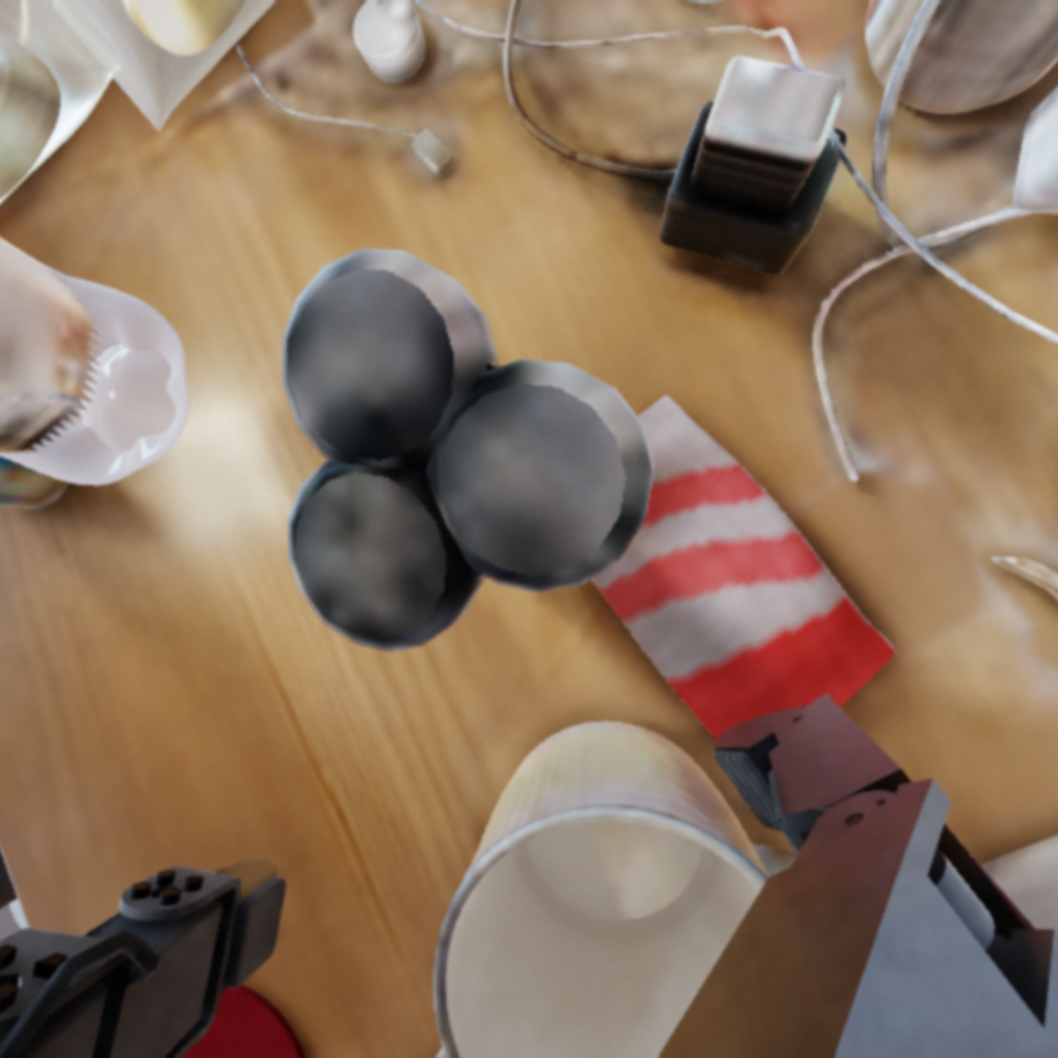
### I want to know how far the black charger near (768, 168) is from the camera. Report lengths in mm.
158 mm

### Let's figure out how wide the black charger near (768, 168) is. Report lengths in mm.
46 mm

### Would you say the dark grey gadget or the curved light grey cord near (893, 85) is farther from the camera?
the curved light grey cord

